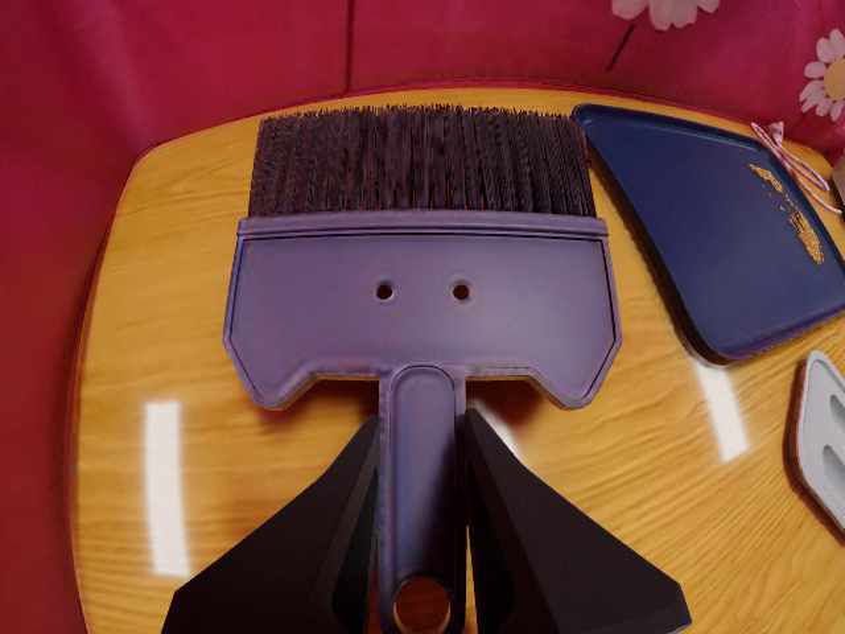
Q: How much do the fingers need to go left or right to get in line with the crumbs at column 812, row 251? (in millimeters) Use a full sentence.
A: Compared with the fingertips, the crumbs at column 812, row 251 sits off to the side by 365 mm right.
Q: How much do the fingers need to go left or right to get in line with the dark blue tray at column 720, row 287? (in millimeters) Use a full sentence.
A: Compared with the fingertips, the dark blue tray at column 720, row 287 sits off to the side by 186 mm right.
Q: In camera terms, does the TCP go up or down to point at the crumbs at column 812, row 251? Use a full sentence.
A: To aim directly at the crumbs at column 812, row 251, the end effector must shift, in its own camera frame, up.
